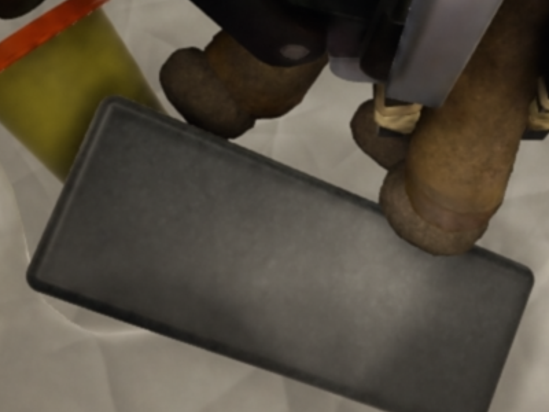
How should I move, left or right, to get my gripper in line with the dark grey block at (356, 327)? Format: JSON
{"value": "left"}

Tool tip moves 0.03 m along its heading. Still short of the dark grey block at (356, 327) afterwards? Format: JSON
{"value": false}

